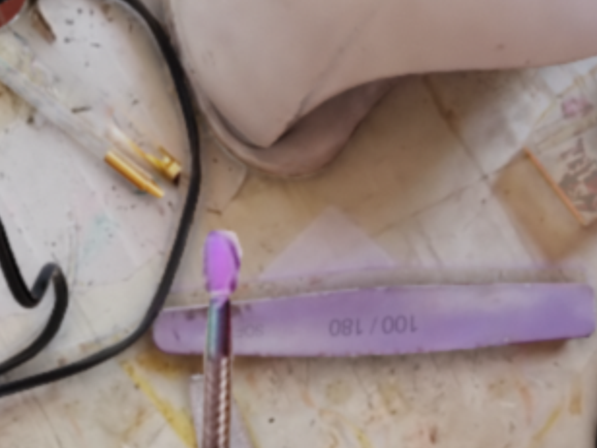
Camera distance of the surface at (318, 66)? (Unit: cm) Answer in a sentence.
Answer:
The estimated depth of the surface at (318, 66) from the camera is 19.3 centimetres.
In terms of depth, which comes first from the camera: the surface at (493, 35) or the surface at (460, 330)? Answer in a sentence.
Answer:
Depth-wise, of the surface at (493, 35) and the surface at (460, 330), the nearer is the surface at (493, 35).
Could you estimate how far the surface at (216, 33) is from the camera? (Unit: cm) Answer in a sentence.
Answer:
The surface at (216, 33) is at a depth of 20.9 centimetres.
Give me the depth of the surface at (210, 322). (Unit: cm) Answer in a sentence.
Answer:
The depth of the surface at (210, 322) is 10.5 centimetres.
